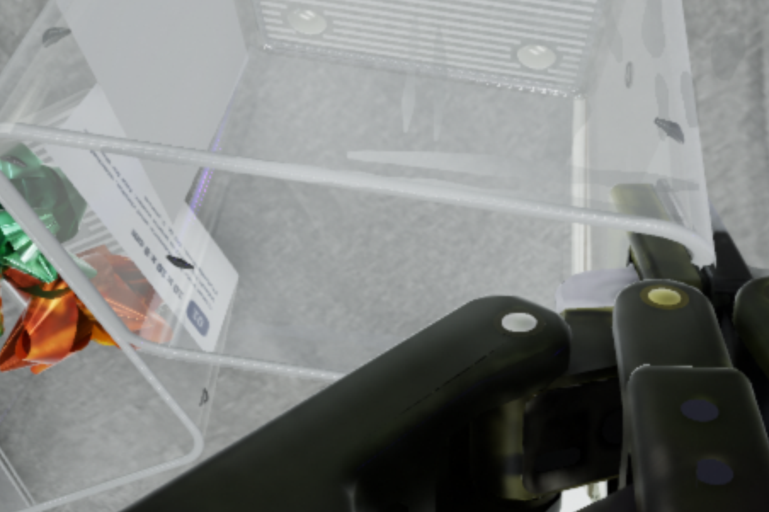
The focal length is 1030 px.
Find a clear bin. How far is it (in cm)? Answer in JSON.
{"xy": [400, 147], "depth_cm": 13.2}
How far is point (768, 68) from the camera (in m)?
0.30
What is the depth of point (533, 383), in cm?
11.2
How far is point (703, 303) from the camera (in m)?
0.12
